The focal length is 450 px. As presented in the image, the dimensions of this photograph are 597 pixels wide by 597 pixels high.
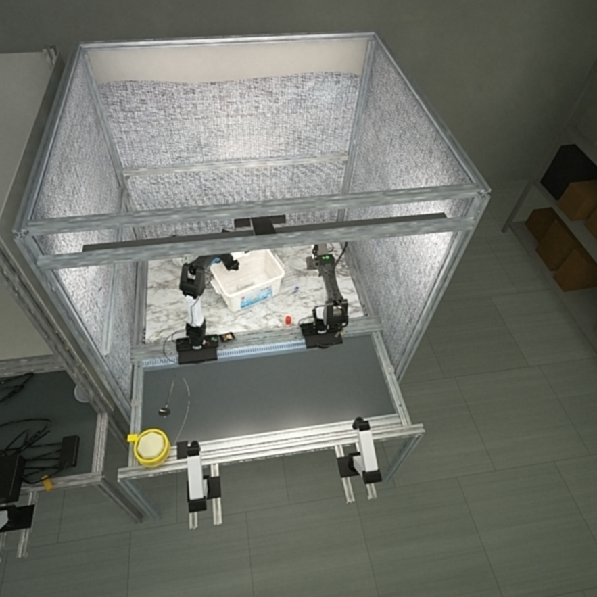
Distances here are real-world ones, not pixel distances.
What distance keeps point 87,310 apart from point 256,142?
3.943ft

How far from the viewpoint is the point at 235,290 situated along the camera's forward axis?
2.335 meters

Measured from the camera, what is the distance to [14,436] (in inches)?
72.60

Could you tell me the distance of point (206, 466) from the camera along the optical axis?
1839mm

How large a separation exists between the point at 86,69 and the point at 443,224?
1551mm

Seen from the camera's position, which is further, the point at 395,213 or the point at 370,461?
the point at 395,213

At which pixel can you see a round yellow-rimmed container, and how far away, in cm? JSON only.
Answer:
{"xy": [155, 452], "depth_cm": 176.2}

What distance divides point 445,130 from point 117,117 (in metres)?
1.444

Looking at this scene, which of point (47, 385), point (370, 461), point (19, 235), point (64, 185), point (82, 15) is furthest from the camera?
point (82, 15)

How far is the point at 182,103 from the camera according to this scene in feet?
6.585

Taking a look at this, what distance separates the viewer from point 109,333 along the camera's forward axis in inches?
67.23

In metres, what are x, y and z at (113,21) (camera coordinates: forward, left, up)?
(2.633, 1.128, 1.685)

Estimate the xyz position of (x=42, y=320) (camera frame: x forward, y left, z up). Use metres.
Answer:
(1.368, 0.795, -0.067)

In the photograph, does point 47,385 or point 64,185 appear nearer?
point 64,185

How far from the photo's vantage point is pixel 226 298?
221.8 centimetres

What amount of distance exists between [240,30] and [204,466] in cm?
259.8

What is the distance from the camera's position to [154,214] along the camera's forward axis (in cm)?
113.8

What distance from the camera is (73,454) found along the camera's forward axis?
178.3 centimetres
